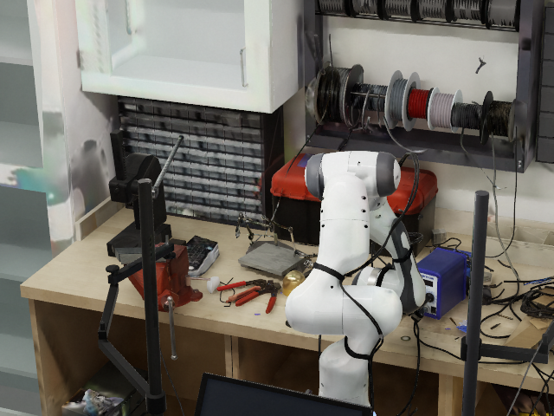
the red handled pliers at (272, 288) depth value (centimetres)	379
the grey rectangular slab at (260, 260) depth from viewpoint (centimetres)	390
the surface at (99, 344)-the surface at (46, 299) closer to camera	surface at (99, 344)
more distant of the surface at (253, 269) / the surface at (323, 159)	surface at (253, 269)
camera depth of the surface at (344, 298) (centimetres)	291
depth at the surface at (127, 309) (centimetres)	375
